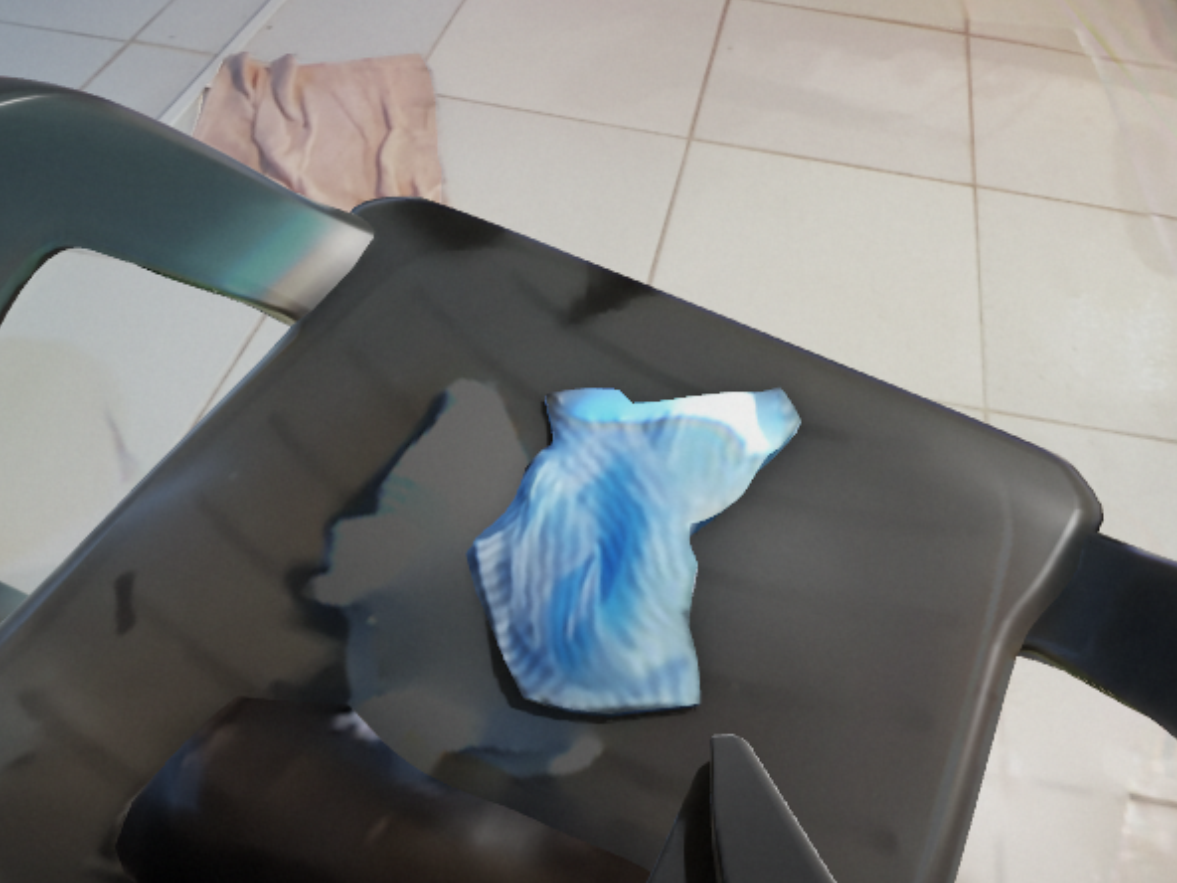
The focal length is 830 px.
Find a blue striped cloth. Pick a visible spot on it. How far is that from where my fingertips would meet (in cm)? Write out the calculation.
Where the fingertips would meet: pixel (722, 800), depth ≈ 7.9 cm
Blue striped cloth: pixel (585, 512), depth ≈ 35.0 cm
Ahead = object depth - fingertip depth = 35.0 - 7.9 = 27.1 cm
Right of the fingertips ≈ -5.2 cm
Down from the fingertips ≈ -1.1 cm
Total distance = √(ahead² + right² + down²) = √(27.1² + (-5.2)² + (-1.1)²) = 27.6 cm
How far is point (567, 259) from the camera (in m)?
0.45
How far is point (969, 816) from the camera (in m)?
0.32
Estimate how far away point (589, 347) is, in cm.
42.1
